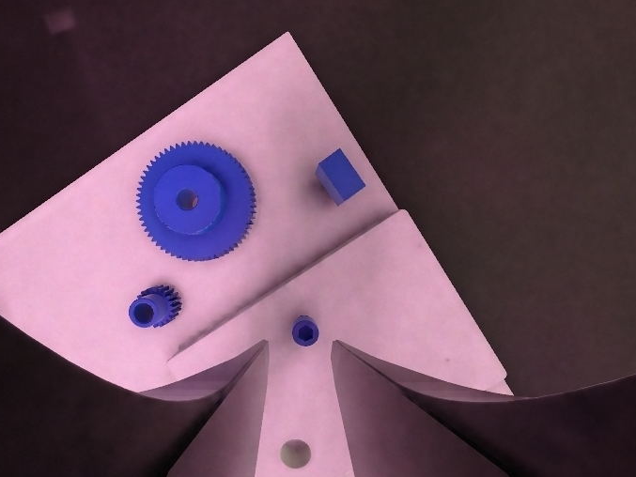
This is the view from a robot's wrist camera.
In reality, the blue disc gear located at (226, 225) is 6.3 cm wide.
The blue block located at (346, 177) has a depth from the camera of 11.9 cm.
